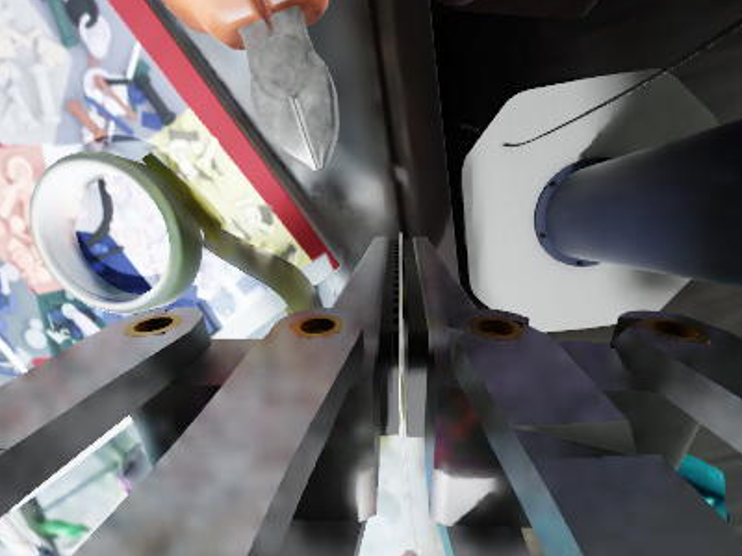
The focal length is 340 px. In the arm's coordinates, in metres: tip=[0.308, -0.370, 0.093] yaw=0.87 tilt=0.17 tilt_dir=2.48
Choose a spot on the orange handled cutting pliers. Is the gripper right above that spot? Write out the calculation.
Orange handled cutting pliers: at (238, 15)
Spot straight below the gripper: (400, 264)
Offset right in the image ≈ -0.046 m
Offset up in the image ≈ 0.070 m
Image right, in the arm's axes = (cos(yaw), sin(yaw)) = (cos(0.87), sin(0.87)) = (0.645, 0.764)
Image up, in the arm's axes = (-sin(yaw), cos(yaw)) = (-0.764, 0.645)
Move = offset right × image right + offset up × image up = -0.046 × (0.645, 0.764) + 0.070 × (-0.764, 0.645) = (-0.083, 0.010) m
Goal = tip + move = (0.308, -0.370) + (-0.083, 0.010) = (0.225, -0.360) m
Distance to move = √((-0.083)² + 0.010²) = 0.084 m
Lined up (within 0.02 m)? 0.084 ≥ 0.02, so no
